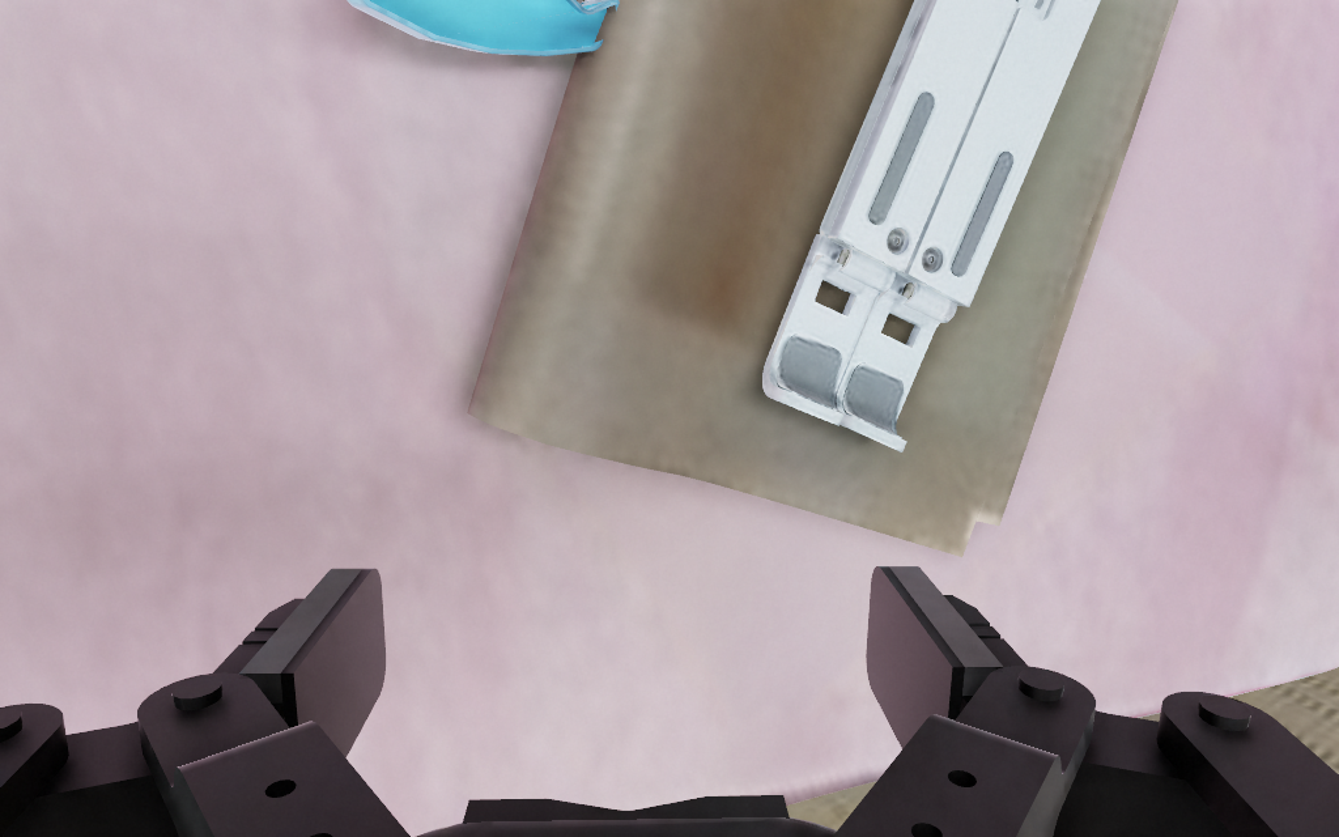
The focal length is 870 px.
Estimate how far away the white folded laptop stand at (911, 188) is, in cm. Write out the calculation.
Physical size ≈ 6.2 cm
Edges: (847, 161), (1002, 228)
Size in the image = √((1002 - 847)² + (228 - 161)²) = 169 px
Distance from the camera = focal length × physical size / size in the image = 870 × 6.2 / 169 = 31.9 cm
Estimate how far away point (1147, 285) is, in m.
0.36
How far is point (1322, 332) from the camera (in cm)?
40.5
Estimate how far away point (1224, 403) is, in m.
0.39
